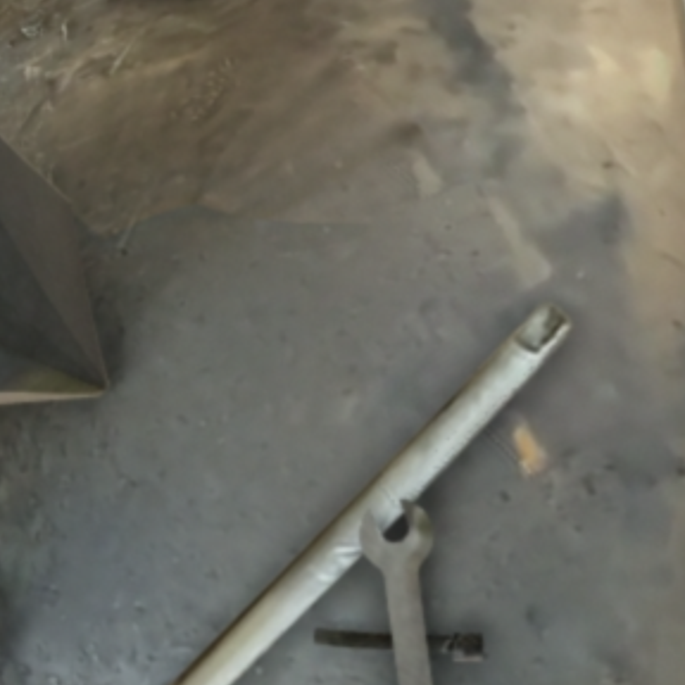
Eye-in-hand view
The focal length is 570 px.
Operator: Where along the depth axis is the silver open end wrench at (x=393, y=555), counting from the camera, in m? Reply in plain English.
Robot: In this image, the depth of the silver open end wrench at (x=393, y=555) is roughly 0.151 m.
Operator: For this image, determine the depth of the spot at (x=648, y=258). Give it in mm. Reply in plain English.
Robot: From the lens, the spot at (x=648, y=258) is about 183 mm away.
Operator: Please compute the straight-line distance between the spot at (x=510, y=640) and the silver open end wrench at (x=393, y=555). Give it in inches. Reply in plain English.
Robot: The vector from the spot at (x=510, y=640) to the silver open end wrench at (x=393, y=555) has a length of 1.9 in.
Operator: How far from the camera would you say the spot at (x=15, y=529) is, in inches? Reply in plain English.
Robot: The spot at (x=15, y=529) lies at roughly 7.1 in from the camera.
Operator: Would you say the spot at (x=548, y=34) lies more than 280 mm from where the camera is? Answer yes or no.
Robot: no
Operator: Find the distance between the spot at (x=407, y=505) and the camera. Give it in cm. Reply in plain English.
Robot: From the viewpoint of this photo, the spot at (x=407, y=505) is 15.3 cm away.
